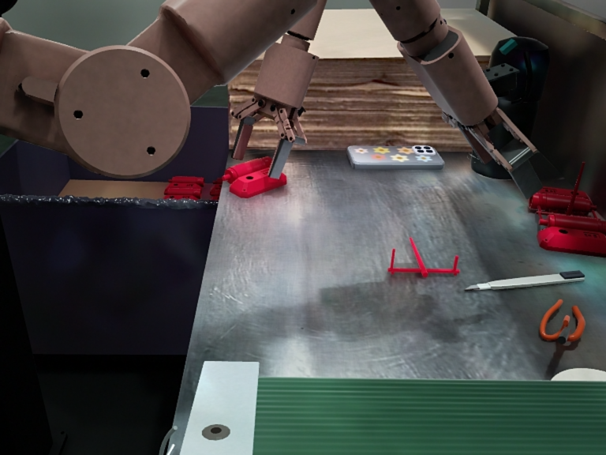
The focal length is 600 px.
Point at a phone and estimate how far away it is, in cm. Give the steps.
Location: (392, 158)
Edges: (348, 157), (441, 157)
Apparent span = 441 - 348 = 93 px
Actual span ≈ 16.1 cm
Depth = focal length · actual span / apparent span = 600 · 16.1 / 93 = 103.9 cm
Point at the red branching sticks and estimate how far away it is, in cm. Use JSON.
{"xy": [450, 271], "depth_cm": 73.6}
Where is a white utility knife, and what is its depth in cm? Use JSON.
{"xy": [536, 280], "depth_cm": 72.8}
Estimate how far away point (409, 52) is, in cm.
55.2
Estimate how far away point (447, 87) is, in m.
0.541
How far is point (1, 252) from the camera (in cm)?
85.0
